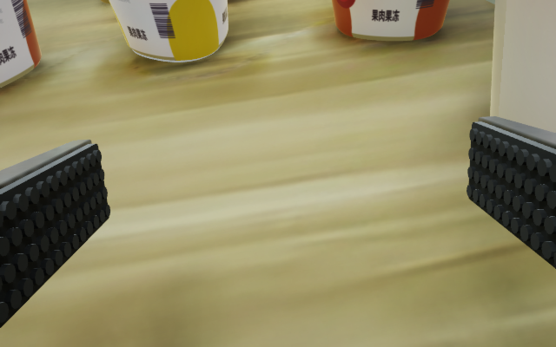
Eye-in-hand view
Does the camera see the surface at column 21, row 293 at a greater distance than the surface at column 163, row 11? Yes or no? no
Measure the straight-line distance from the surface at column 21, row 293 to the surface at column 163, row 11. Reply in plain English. Somewhere around 20.5 cm.
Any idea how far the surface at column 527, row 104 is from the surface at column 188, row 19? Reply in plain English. Close to 17.8 cm.
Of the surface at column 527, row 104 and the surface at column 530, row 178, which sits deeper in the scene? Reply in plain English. I'd go with the surface at column 527, row 104.
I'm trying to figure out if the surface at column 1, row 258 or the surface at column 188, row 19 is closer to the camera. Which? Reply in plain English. The nearer one is the surface at column 1, row 258.
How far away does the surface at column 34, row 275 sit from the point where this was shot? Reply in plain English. I'd estimate 8.4 cm.
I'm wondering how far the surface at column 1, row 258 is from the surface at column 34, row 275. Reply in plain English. About 0.9 cm.
